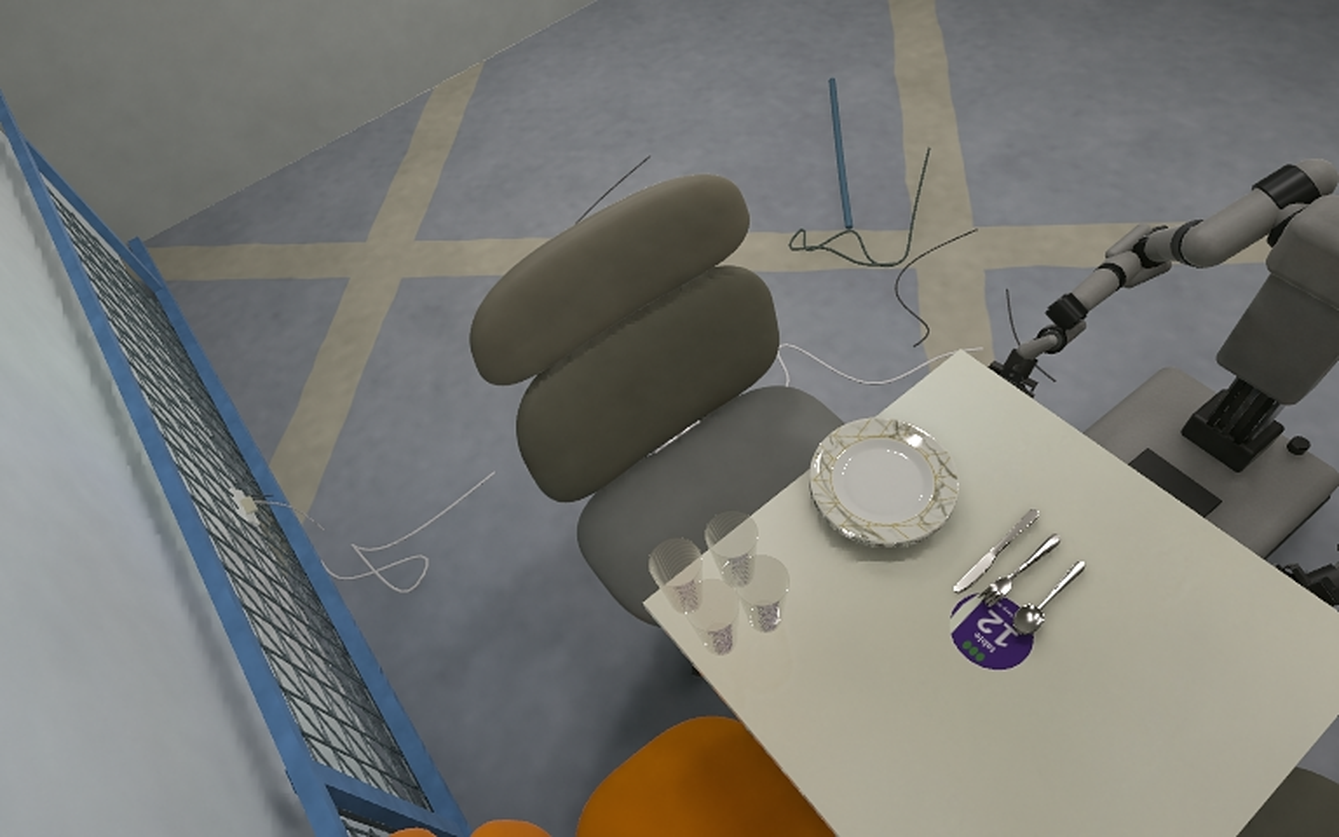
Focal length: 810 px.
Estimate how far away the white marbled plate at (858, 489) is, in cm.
137.2
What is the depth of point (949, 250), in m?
2.742
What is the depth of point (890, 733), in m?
1.210
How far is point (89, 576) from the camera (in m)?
1.273
